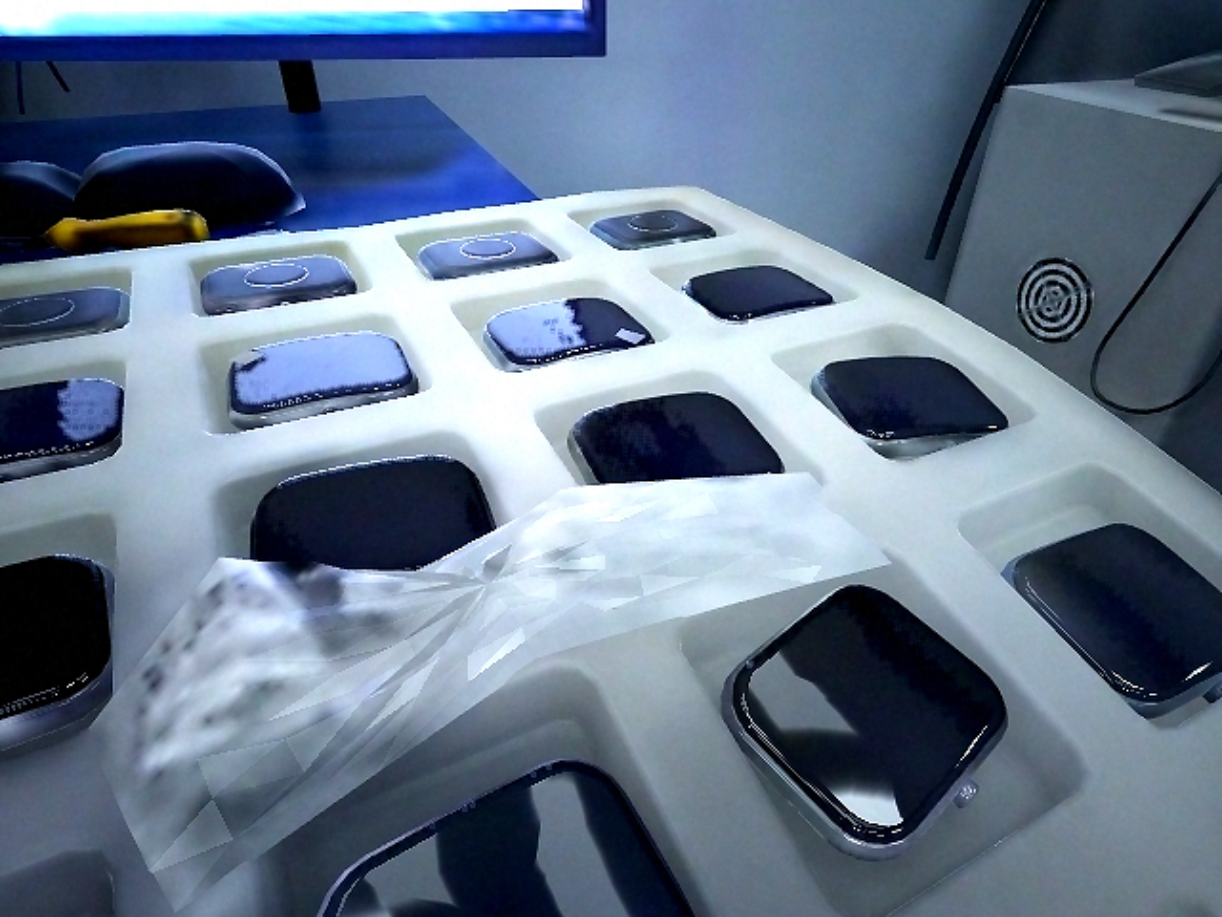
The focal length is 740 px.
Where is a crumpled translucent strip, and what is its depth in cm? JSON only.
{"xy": [266, 728], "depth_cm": 11.5}
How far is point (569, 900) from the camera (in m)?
0.106
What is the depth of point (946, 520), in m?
0.170
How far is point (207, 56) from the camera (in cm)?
52.7
